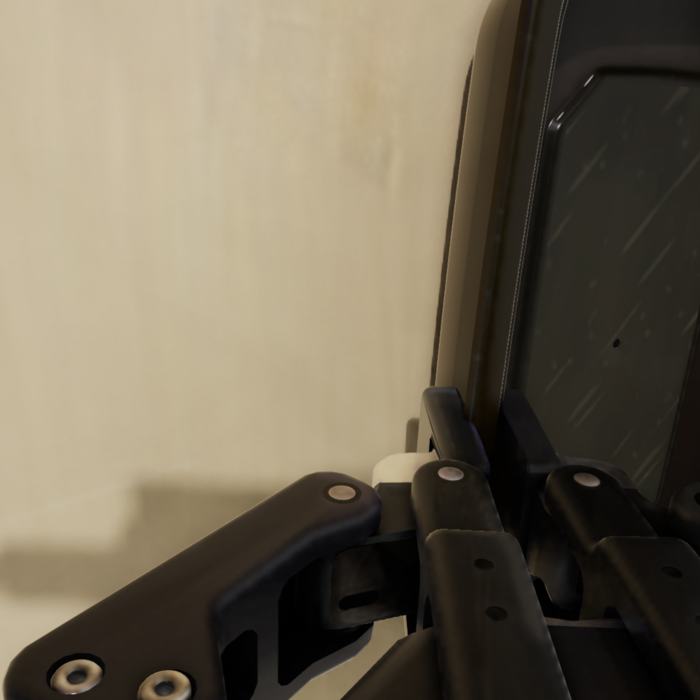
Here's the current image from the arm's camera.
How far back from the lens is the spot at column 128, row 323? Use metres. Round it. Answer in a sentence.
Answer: It's roughly 0.16 m from the lens.
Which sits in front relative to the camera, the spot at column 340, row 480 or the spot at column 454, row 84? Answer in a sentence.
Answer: The spot at column 340, row 480 is in front.
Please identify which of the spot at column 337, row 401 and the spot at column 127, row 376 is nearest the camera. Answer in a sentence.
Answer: The nearer one is the spot at column 127, row 376.
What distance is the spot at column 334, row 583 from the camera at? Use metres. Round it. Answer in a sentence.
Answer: It's roughly 0.11 m from the lens.
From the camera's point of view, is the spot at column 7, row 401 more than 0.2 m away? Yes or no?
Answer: No
